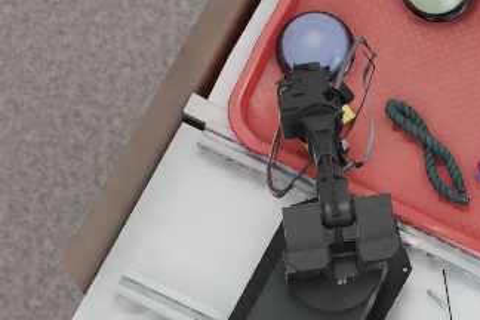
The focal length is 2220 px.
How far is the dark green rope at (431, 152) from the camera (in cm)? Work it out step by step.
Actual span ≈ 13.5 cm
Endpoints: (398, 100), (463, 204)
Apparent span = √((463 - 398)² + (204 - 100)²) = 123 px
Distance = focal length · actual span / apparent span = 2220 · 13.5 / 123 = 243.7 cm
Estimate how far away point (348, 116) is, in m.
2.436
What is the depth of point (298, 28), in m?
2.432
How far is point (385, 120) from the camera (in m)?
2.445
